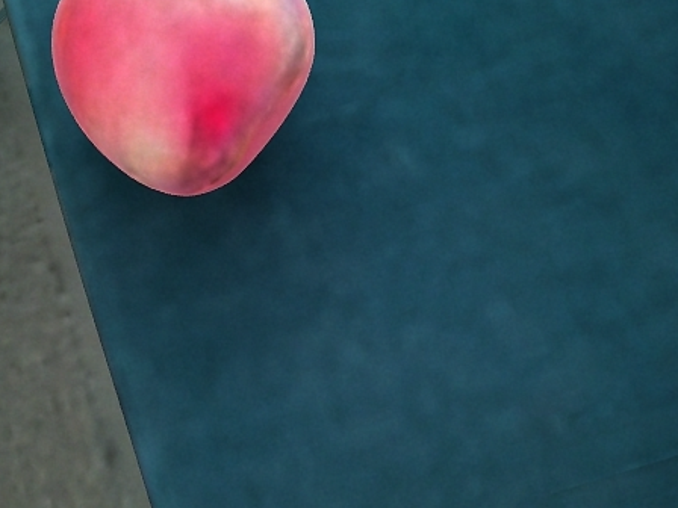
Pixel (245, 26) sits 34.8 centimetres from the camera.
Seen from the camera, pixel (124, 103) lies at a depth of 34.4 centimetres.
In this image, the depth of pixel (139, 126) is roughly 34.3 centimetres.
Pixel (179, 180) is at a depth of 34.7 centimetres.
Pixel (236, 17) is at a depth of 34.7 centimetres.
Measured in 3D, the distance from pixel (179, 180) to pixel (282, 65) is 4.4 centimetres.
